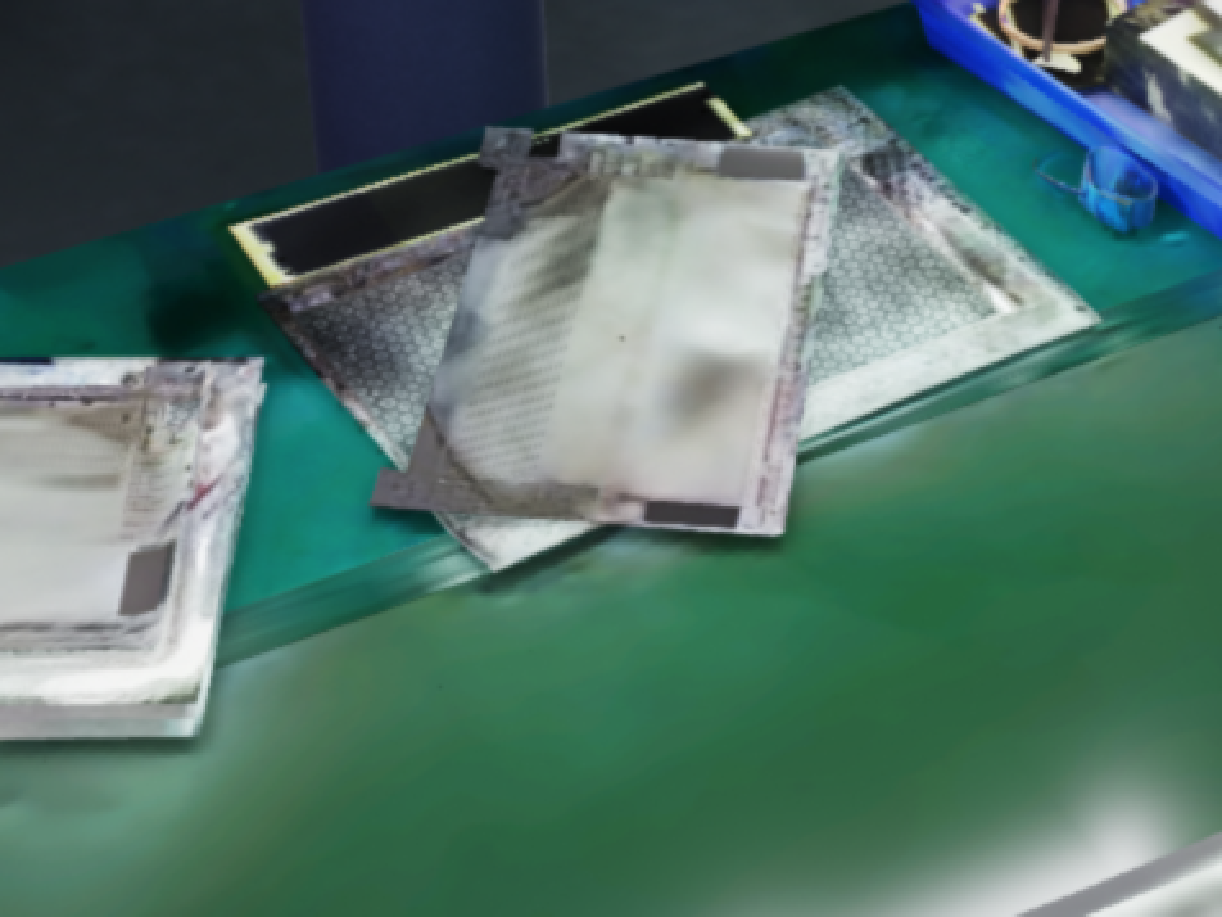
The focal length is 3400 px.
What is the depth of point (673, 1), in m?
3.65
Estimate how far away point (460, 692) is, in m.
1.76
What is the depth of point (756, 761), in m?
1.73
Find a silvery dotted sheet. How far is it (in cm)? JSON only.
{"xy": [946, 286], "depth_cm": 204.3}
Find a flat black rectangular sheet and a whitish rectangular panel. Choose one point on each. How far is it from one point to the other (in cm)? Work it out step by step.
Flat black rectangular sheet: pixel (352, 227), depth ≈ 207.1 cm
Whitish rectangular panel: pixel (625, 358), depth ≈ 197.1 cm
Difference in the image plane ≈ 18.9 cm
Depth difference = 207.1 - 197.1 = 10.0 cm
Distance = √(difference in the image plane² + depth difference²) = √(18.9² + 10.0²) = 21.4 cm
